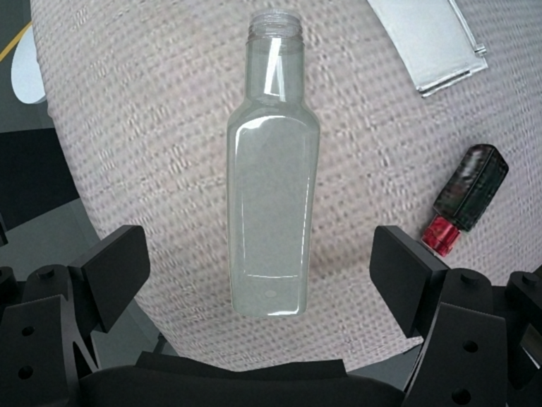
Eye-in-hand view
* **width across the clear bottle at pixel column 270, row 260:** 2.1 inches.
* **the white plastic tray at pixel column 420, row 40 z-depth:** 6.9 inches.
